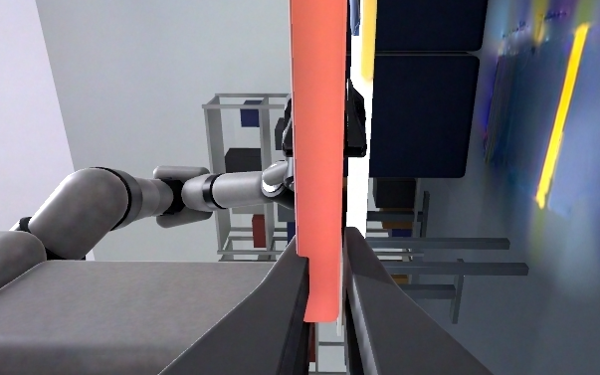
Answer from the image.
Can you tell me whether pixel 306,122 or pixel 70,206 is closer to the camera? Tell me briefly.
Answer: It's pixel 306,122.
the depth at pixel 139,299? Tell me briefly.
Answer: About 38.9 cm.
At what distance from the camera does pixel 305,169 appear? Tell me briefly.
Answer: Depth: 7.9 cm.
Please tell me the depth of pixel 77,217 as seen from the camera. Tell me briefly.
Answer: That's 53.3 cm.
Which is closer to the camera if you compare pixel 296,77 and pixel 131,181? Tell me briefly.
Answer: Pixel 296,77 sits closer.
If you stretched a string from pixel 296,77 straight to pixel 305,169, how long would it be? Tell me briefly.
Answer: 1.7 cm or so.
